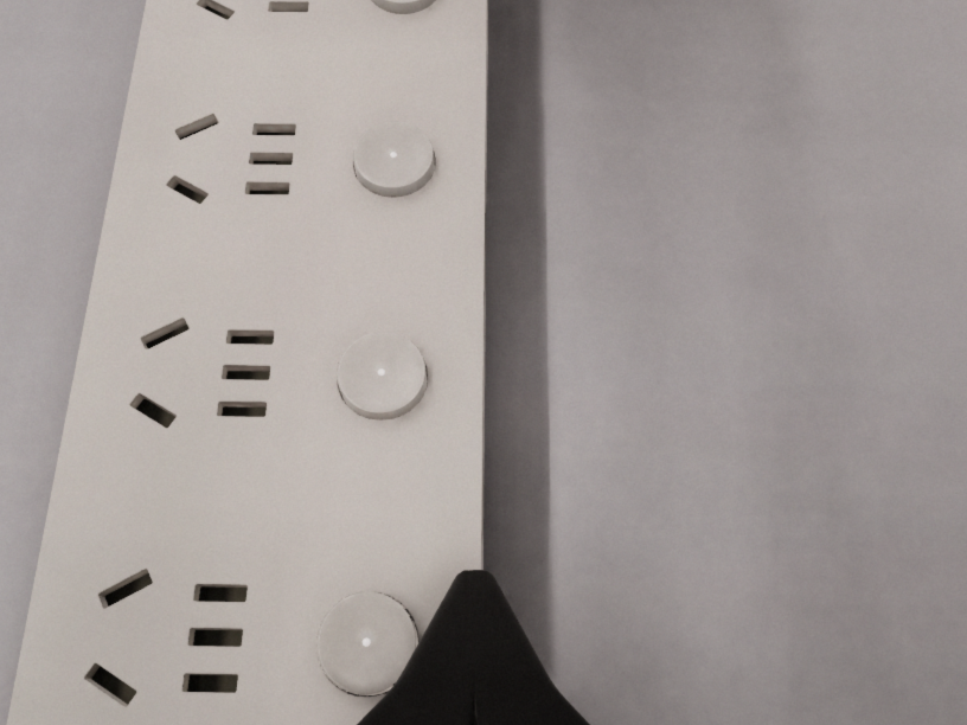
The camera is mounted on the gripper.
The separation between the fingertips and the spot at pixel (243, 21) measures 121 millimetres.
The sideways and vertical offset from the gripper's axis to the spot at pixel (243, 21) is 46 millimetres left and 66 millimetres up.
